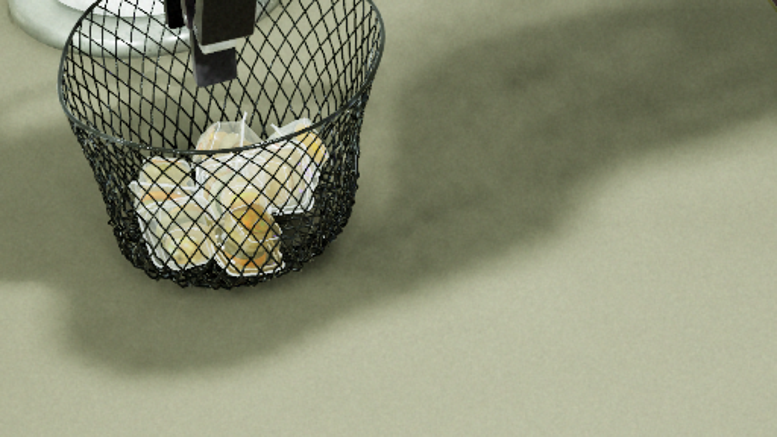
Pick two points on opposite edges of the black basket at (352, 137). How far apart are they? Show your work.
True size ≈ 14.7 cm
Edges: (80, 144), (359, 144)
Size in pixels = 359 - 80 = 279 px
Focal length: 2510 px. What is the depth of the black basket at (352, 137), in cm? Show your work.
Distance from the camera = focal length * true size / size in pixels = 2510 * 14.7 / 279 = 132.2 cm
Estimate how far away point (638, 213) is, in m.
1.360
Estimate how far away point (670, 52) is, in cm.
149.8
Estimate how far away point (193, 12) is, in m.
1.203
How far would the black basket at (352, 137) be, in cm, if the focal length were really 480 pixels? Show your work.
Distance from the camera = focal length * true size / size in pixels = 480 * 14.7 / 279 = 25.3 cm
